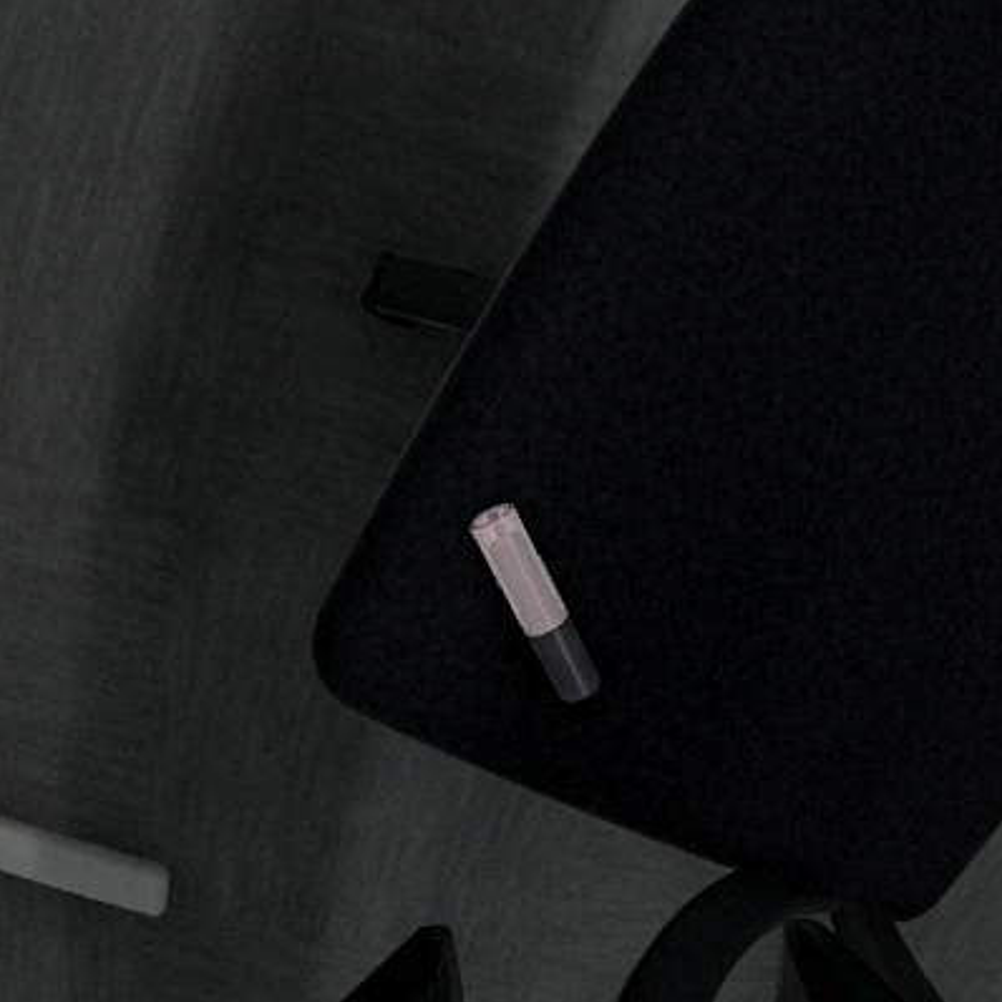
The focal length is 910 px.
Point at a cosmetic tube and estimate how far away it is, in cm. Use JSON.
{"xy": [529, 575], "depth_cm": 36.1}
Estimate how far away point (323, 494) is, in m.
0.833
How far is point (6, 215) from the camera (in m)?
0.676
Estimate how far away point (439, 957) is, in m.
0.081
